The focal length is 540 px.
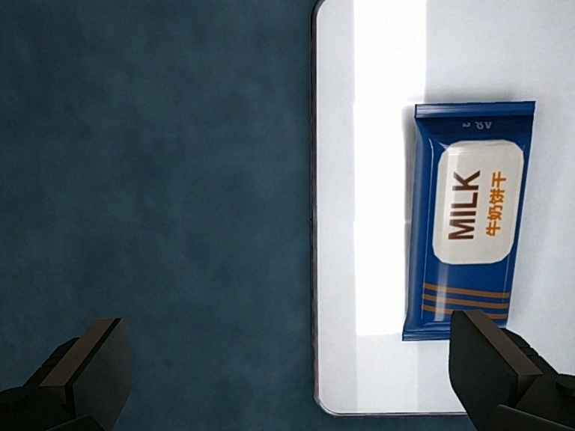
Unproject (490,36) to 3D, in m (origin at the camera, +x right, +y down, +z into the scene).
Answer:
(0.098, -0.086, 0.261)

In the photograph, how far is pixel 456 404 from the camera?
0.303 meters

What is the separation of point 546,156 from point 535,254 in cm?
5.2

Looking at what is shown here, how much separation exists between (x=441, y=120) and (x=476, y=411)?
0.515 feet

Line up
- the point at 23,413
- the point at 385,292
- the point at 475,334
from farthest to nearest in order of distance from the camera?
the point at 385,292 → the point at 475,334 → the point at 23,413

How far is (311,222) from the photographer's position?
0.916ft

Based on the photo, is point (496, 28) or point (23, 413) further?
point (496, 28)

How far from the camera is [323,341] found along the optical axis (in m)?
0.294

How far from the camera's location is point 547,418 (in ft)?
0.293

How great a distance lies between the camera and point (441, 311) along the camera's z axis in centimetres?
27.1

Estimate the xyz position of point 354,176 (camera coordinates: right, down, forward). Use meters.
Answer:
(0.034, -0.020, 0.275)

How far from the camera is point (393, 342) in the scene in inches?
11.58

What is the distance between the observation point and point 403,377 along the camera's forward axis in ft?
0.980

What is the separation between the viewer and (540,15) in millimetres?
259

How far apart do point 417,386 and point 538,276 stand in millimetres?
89

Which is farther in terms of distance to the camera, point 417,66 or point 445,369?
point 445,369

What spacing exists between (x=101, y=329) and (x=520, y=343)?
10.0cm

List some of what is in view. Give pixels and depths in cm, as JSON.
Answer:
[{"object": "blue cookie pack", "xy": [484, 221], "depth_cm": 25.5}]
